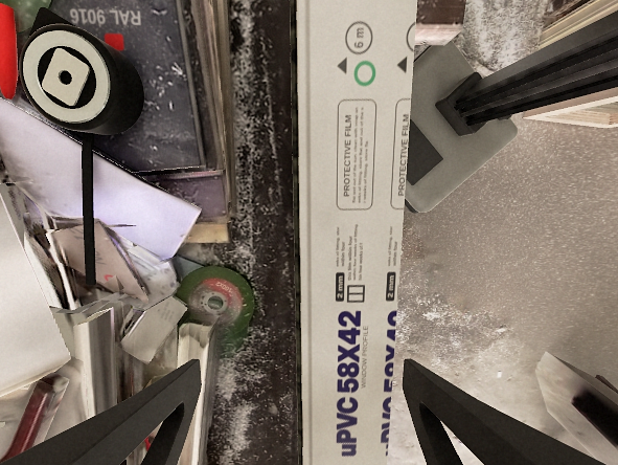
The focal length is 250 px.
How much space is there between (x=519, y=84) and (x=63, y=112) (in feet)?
2.702

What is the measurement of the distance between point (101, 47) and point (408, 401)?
23.5cm

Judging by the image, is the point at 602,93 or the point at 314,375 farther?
the point at 602,93

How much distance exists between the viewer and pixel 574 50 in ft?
1.503

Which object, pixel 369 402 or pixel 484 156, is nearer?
pixel 369 402

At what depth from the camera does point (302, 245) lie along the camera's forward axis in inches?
5.38

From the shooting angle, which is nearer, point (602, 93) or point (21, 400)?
point (21, 400)

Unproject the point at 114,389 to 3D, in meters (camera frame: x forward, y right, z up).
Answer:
(0.242, -0.185, -0.146)

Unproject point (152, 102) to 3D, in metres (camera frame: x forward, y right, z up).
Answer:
(0.165, -0.111, 0.093)

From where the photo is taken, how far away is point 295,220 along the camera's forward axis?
0.445ft

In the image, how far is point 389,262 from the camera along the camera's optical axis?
140 millimetres

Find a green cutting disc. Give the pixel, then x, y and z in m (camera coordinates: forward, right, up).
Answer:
[187,294], at (0.274, -0.134, -0.066)

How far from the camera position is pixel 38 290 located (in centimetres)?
18.0

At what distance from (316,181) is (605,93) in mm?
1237

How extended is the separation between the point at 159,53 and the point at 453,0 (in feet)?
0.881

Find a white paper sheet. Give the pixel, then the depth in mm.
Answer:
(24, 132), 157 mm

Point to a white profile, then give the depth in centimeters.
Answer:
(356, 224), 13.4 centimeters

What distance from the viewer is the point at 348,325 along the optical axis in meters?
0.150

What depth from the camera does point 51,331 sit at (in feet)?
0.646

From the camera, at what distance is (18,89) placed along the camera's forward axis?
0.160 metres

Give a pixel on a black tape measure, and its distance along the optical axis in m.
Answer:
(109, 102), 0.139 m
